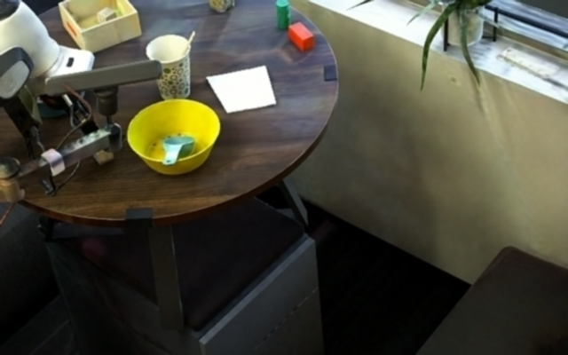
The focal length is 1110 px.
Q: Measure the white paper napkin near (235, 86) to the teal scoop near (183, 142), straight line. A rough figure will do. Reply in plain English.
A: approx 0.2 meters
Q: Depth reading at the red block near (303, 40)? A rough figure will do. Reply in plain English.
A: About 2.3 meters from the camera.
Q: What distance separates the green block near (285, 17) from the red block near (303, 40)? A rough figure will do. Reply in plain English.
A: The distance is about 0.1 meters.
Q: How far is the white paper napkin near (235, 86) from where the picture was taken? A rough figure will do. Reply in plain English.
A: Maybe 2.3 meters.
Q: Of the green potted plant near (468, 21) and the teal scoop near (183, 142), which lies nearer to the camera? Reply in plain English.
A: That's the teal scoop.
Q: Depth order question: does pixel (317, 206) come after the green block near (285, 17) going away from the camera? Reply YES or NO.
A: YES
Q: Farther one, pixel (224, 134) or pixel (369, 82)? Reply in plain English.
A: Pixel (369, 82) sits farther back.
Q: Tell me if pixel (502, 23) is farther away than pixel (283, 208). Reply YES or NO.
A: NO
